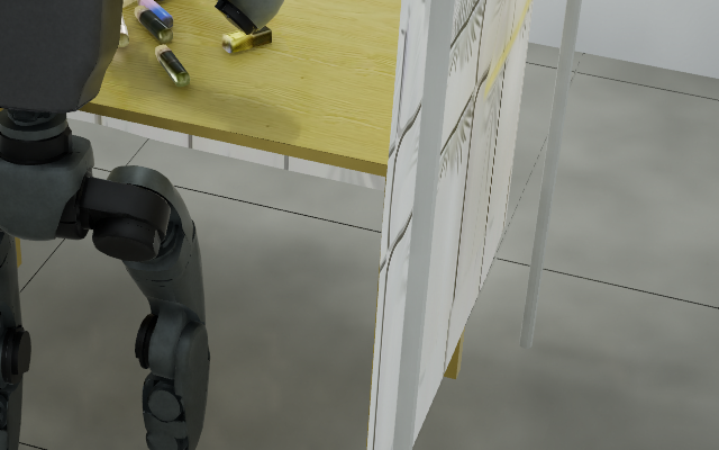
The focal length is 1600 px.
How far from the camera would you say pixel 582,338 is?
2.93 m.
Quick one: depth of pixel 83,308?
2.93 m.
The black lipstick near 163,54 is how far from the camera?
2.15 m.
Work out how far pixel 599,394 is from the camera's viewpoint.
2.81 m.
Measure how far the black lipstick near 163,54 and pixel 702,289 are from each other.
1.35 m.
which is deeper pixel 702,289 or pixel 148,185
Pixel 702,289.
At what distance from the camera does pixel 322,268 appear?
3.07 m.
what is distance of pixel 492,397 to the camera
2.78 m.
